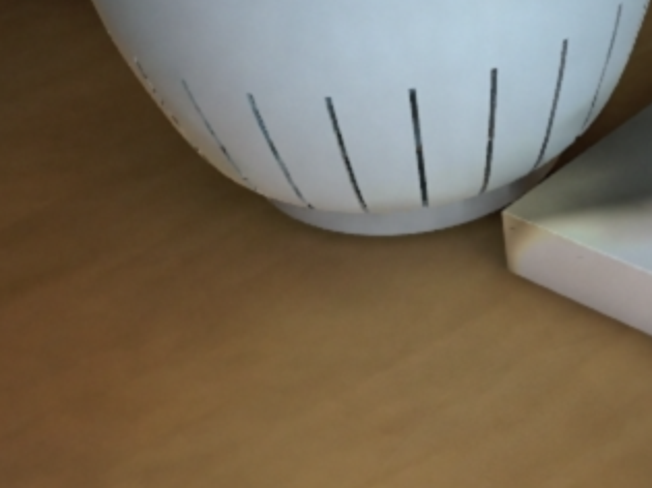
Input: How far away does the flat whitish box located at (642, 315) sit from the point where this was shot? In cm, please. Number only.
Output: 60.7
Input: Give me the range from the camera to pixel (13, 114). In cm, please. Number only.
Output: 80.0
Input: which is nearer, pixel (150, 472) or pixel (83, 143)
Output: pixel (150, 472)
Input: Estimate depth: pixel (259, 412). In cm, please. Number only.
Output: 60.7
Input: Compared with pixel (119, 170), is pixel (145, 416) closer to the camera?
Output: yes
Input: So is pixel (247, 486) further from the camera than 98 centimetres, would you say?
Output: no
